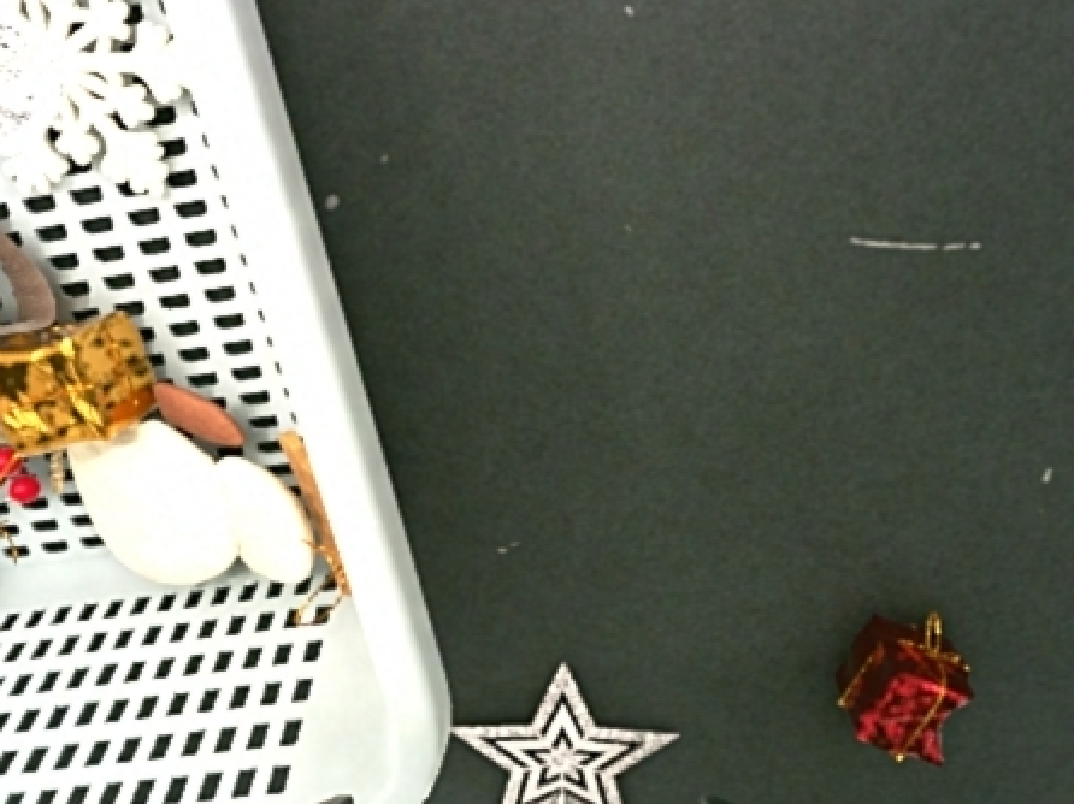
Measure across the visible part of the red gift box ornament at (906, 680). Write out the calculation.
Real size ≈ 5.1 cm
Opposite edges: (875, 745), (936, 619)
Size in pixels = sqrt((936 - 875)^2 + (745 - 619)^2) = 140 px
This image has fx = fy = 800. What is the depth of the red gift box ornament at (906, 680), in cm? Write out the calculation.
Depth = focal length * real size / size in pixels = 800 * 5.1 / 140 = 29.1 cm
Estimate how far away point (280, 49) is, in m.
0.240
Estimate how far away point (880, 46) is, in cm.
23.4
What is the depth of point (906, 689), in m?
0.276
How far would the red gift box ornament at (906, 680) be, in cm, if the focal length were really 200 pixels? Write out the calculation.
Depth = focal length * real size / size in pixels = 200 * 5.1 / 140 = 7.3 cm
